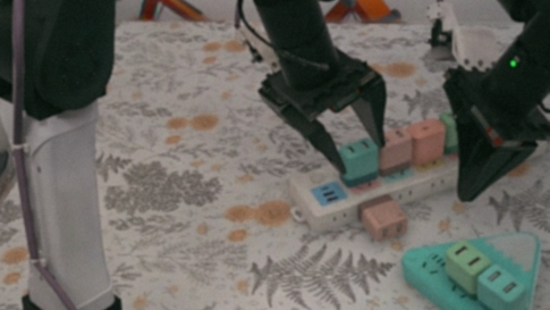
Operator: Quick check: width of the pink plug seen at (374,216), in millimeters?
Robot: 47 mm
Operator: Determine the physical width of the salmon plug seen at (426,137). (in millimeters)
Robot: 40 mm
